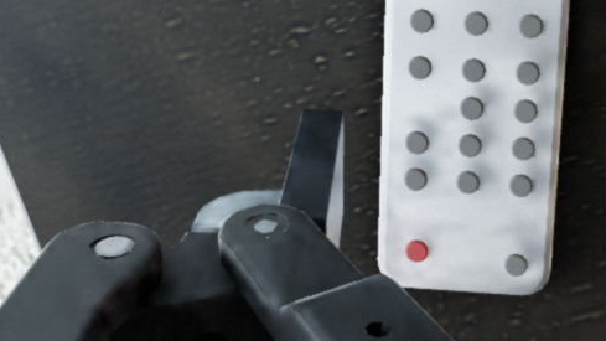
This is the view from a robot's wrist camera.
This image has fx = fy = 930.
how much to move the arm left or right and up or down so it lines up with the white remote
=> 1.2 cm left; 0.1 cm up
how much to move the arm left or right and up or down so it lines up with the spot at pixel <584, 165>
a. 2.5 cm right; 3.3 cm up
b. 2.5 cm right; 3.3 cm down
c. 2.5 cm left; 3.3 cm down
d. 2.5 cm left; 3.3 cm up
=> b
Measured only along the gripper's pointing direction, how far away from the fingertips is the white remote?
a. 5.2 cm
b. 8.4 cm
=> a
